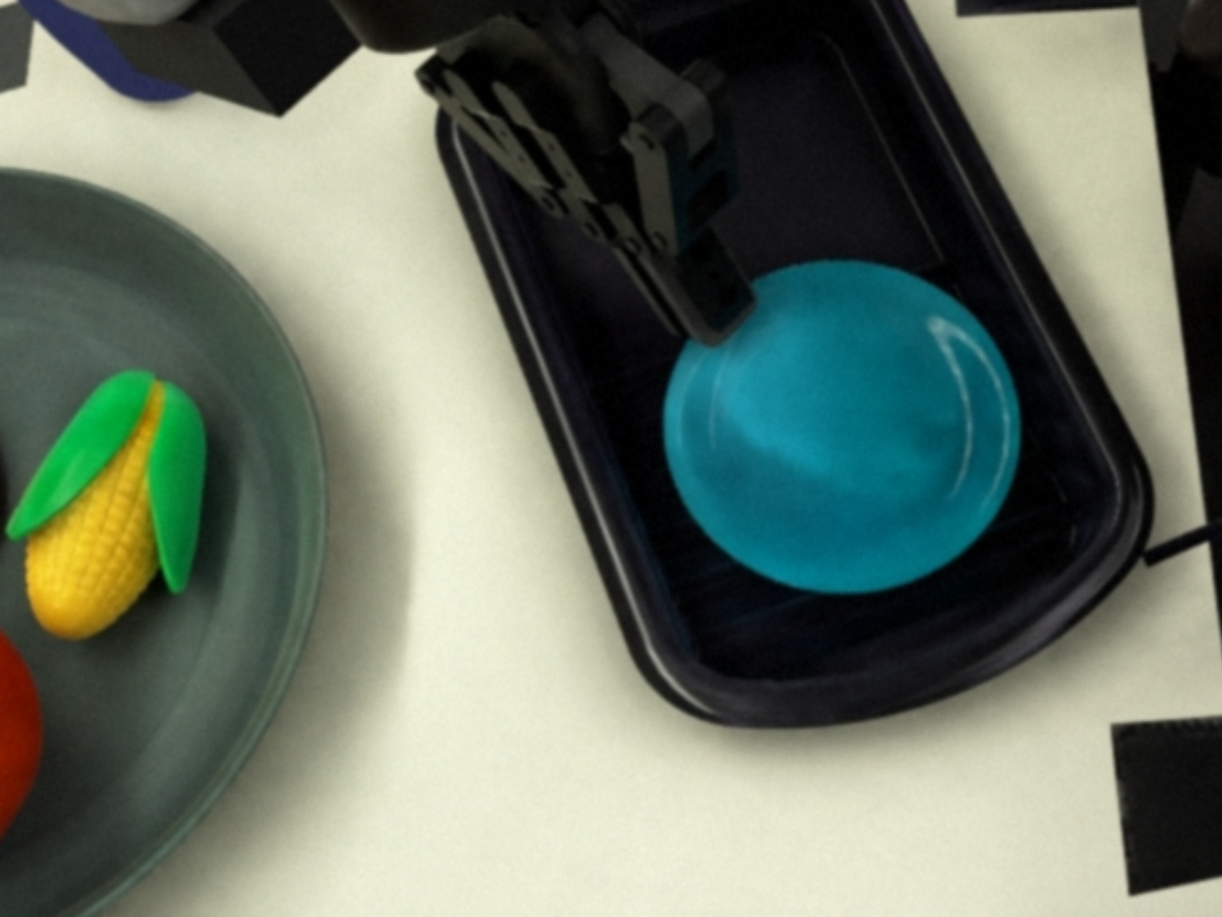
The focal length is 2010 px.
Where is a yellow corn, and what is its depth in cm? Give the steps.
Pixel: (136, 509)
Edge pixels: (50, 632), (188, 396)
Span in the image = √((188 − 50)² + (632 − 396)²) = 273 px
Real span ≈ 7.8 cm
Depth = focal length × real span ÷ span in the image = 2010 × 7.8 ÷ 273 = 57.4 cm
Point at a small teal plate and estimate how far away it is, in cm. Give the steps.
Pixel: (878, 377)
Edge pixels: (719, 546), (968, 312)
Span in the image = √((968 − 719)² + (546 − 312)²) = 342 px
Real span ≈ 10.1 cm
Depth = focal length × real span ÷ span in the image = 2010 × 10.1 ÷ 342 = 59.4 cm
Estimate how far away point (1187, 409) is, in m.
0.60
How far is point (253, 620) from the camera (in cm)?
58.2
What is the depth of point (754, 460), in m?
0.57
